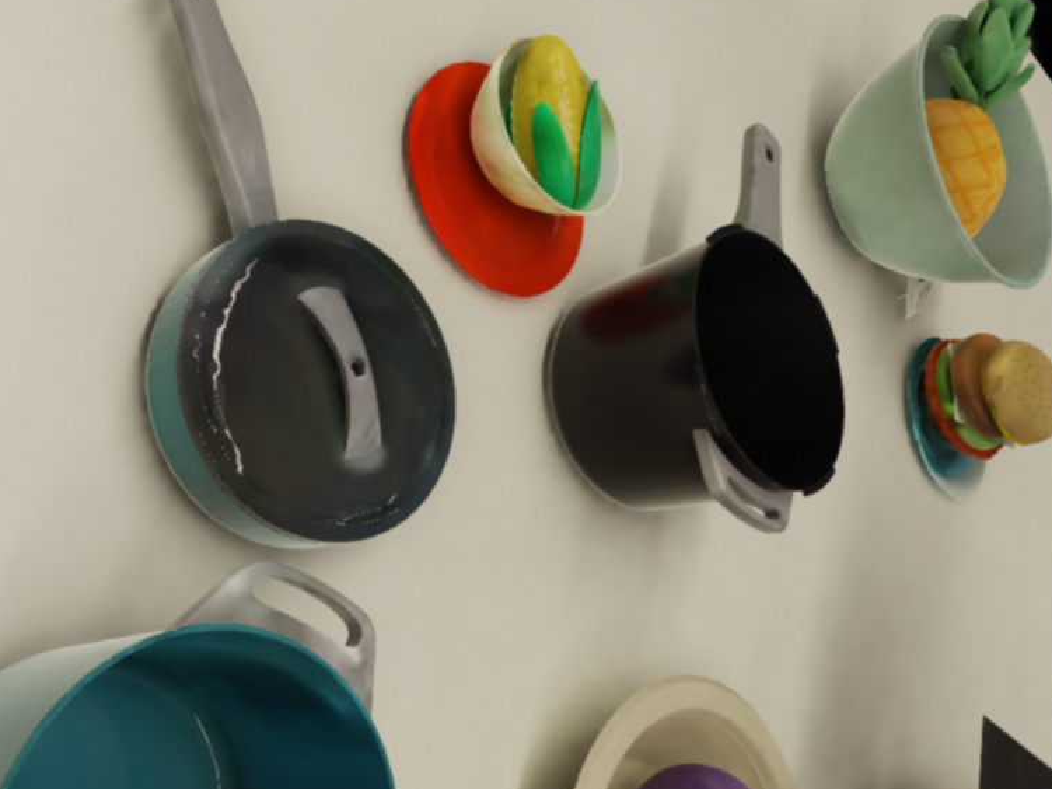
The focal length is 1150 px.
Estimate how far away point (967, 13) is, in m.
0.940
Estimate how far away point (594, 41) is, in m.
0.586
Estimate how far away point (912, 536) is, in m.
0.705
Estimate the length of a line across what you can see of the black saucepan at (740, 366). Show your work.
Real size ≈ 12.0 cm
Endpoints: (641, 269), (836, 460)
Size in pixels = √((836 − 641)² + (460 − 269)²) = 273 px
